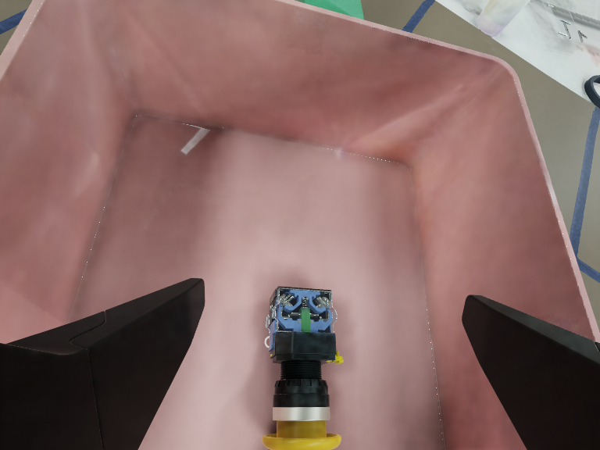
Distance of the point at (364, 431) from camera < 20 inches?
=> Yes
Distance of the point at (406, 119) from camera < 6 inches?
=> No
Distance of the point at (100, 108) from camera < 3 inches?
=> No
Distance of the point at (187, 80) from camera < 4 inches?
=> No
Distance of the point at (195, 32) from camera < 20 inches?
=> Yes
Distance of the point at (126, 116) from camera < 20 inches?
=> Yes
